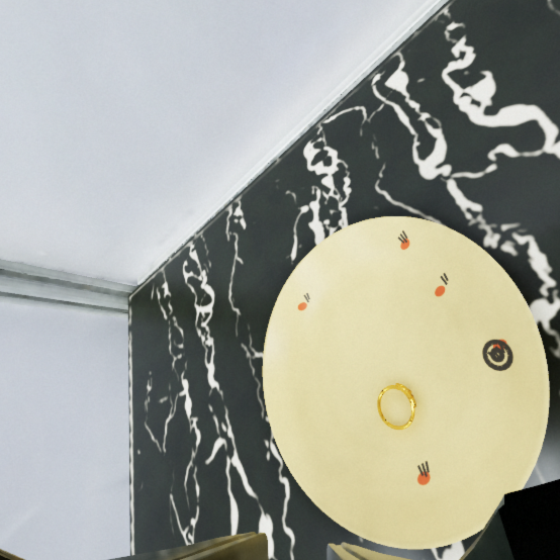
> Which way must you shift to be aligned with the yellow plate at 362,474: left or right? Answer in JSON.
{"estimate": "right"}
> sideways move needed to align with the spot at 349,21? [cm] Answer in JSON. Positive means left.
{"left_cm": -2.8}
> How far ahead of the fingertips is the yellow plate, measured along the gripper's pointing direction? [cm] Answer in JSON.
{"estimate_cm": 8.8}
> From the end effector's own viewpoint, up or down to point at the spot at 349,21? Answer in JSON.
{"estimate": "up"}
